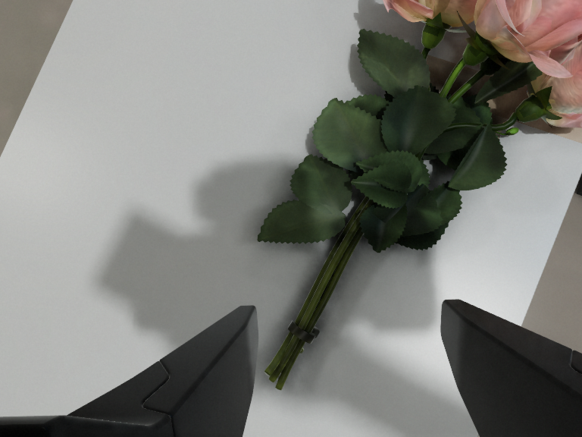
The image puts point (117, 112) at a depth of 32.8 centimeters.
Of the pair point (311, 326) and the pink rose bouquet at (535, 39), the one farther out is point (311, 326).
Between point (308, 169) and point (135, 127), the one more in the foreground is point (308, 169).
